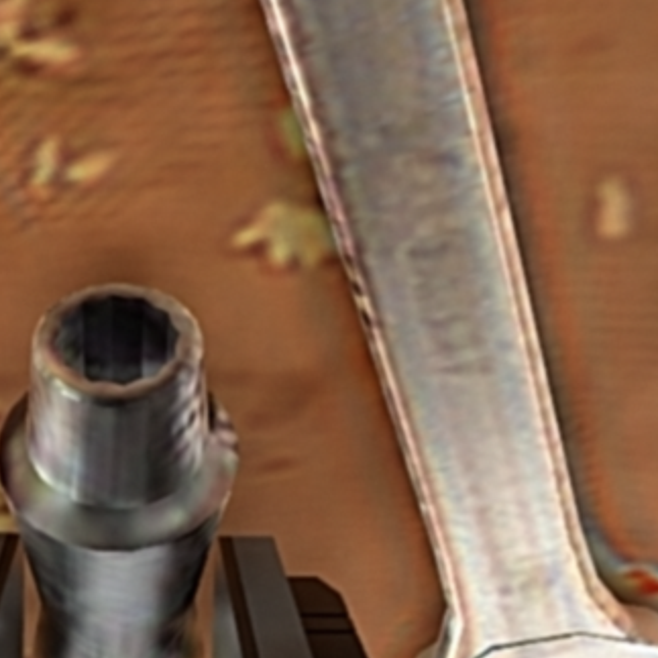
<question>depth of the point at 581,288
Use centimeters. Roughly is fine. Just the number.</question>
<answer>16</answer>
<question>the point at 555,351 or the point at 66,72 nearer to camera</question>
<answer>point at 66,72</answer>
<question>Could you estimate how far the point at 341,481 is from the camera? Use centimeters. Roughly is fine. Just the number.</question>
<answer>17</answer>
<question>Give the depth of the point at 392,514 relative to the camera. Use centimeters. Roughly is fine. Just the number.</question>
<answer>18</answer>
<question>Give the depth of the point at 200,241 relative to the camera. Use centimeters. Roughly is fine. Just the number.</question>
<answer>15</answer>
